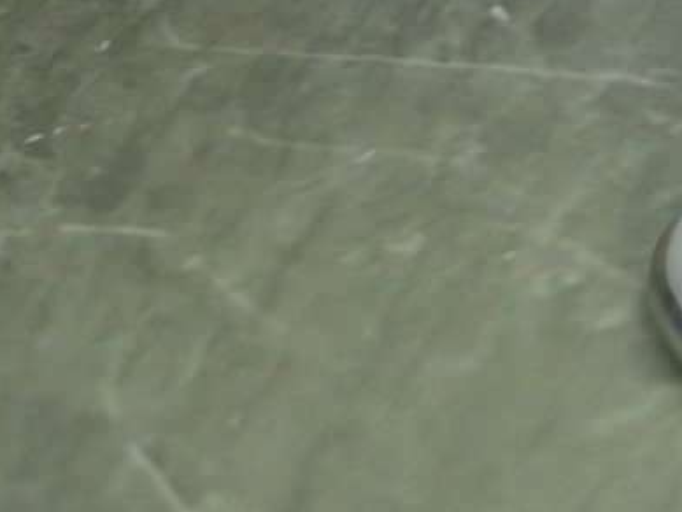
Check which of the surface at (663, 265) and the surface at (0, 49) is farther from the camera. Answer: the surface at (0, 49)
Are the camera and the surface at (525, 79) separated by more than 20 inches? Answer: no
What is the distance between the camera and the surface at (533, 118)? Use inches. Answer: 8.3 inches
